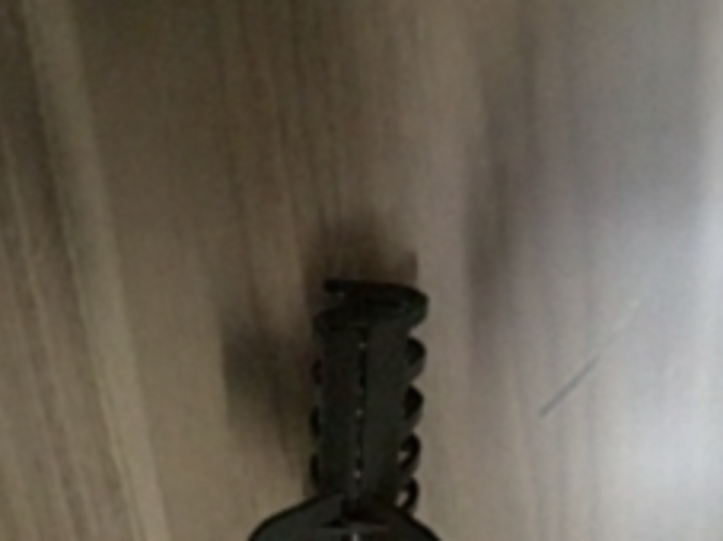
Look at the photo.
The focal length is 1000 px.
**whats closer to the camera pixel (93, 402) or pixel (351, 23)**
pixel (351, 23)

**depth from camera for pixel (30, 217)
Use millimeters. Leave out the unit.**
248

**what depth is pixel (488, 504) at
Use millimeters. Leave out the unit.**
263

